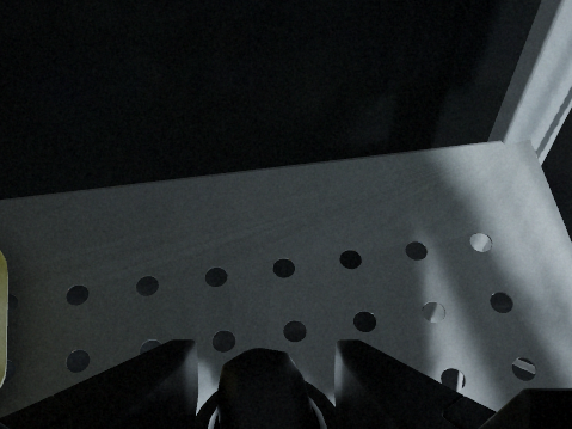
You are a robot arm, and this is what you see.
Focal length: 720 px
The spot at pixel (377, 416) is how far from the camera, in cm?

Maybe 8.3 centimetres.

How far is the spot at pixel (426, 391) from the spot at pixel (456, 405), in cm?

They're about 0.6 centimetres apart.

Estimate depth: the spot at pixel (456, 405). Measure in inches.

I'd say 3.2 inches.

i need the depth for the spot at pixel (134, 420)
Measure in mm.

Maybe 82 millimetres.

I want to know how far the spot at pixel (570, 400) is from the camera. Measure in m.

Close to 0.045 metres.

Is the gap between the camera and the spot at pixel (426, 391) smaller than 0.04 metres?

No.

